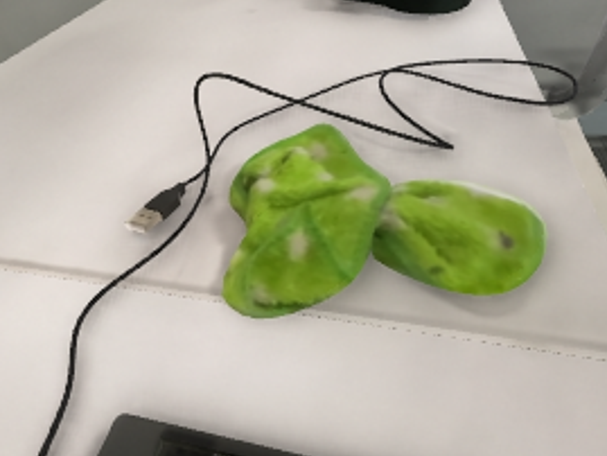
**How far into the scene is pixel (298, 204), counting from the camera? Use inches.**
10.6 inches.

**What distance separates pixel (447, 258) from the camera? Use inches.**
9.7 inches.

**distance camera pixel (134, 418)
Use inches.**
6.9 inches.

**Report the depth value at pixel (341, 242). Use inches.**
9.9 inches.

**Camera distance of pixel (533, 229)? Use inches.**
10.3 inches.

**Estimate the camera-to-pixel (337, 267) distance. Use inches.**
9.6 inches.

